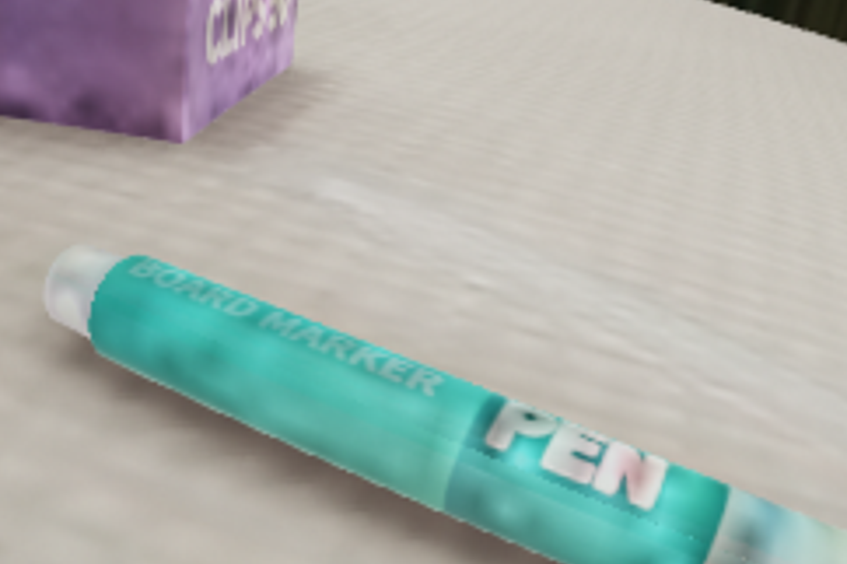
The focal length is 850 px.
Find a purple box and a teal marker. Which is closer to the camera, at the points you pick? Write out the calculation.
Purple box: at (218, 22), depth ≈ 16.7 cm
Teal marker: at (425, 446), depth ≈ 8.6 cm
Compare the depths: 8.6 < 16.7
Answer: teal marker
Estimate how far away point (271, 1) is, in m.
0.194
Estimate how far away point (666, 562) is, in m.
0.080
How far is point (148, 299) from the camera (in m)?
0.097
